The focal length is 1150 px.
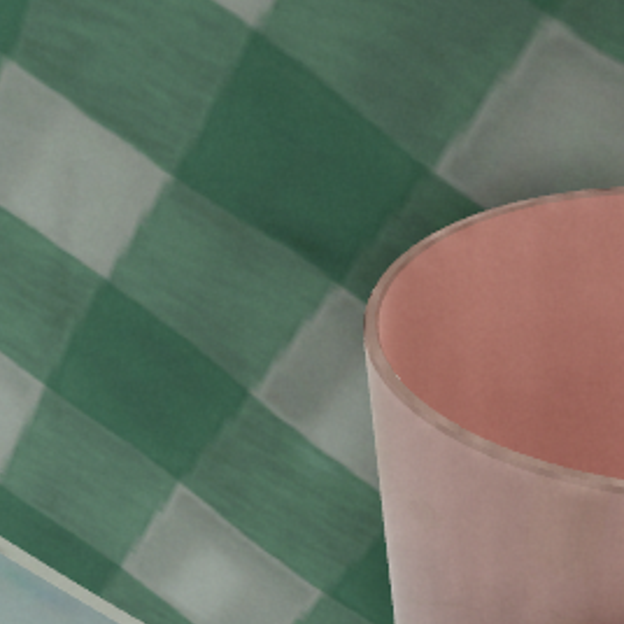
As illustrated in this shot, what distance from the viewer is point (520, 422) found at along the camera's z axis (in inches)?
7.67

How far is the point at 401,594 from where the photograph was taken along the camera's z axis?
158 millimetres

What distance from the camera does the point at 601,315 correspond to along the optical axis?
7.43 inches

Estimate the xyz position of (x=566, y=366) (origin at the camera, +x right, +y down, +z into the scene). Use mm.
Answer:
(41, 9, 193)

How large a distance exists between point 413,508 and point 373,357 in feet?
0.062

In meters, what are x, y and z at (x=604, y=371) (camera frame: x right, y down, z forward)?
(0.047, 0.010, 0.193)

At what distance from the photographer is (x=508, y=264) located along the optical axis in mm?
181

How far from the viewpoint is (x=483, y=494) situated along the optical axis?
12.8 cm

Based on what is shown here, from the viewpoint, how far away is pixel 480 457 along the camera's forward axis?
126mm

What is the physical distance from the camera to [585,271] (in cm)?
18.5

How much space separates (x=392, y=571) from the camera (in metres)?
0.161

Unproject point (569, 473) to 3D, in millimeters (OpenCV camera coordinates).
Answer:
(26, 16, 120)

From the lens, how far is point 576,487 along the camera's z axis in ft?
0.392
